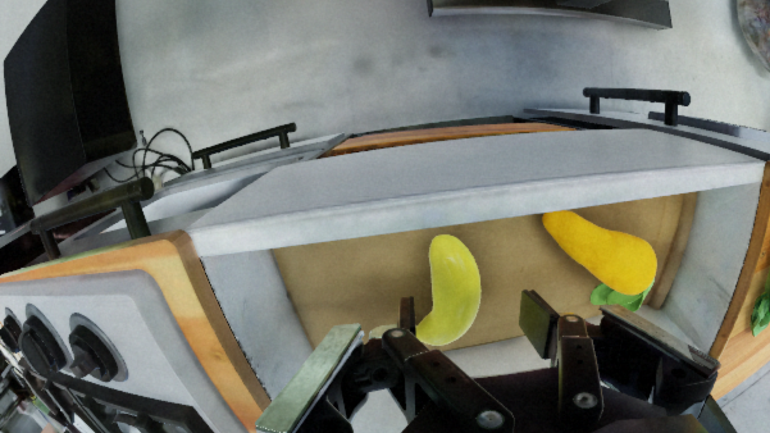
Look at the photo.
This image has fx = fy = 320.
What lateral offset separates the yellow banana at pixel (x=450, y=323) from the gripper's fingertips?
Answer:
Left 6 mm
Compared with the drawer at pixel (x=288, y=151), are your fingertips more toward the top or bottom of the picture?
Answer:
Bottom
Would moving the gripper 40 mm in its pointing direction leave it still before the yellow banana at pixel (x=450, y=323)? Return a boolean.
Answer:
False
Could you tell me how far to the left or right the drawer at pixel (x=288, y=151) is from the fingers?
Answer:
Left 211 mm
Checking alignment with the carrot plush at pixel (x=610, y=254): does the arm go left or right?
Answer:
Right
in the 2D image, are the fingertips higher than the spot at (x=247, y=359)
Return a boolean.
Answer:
True
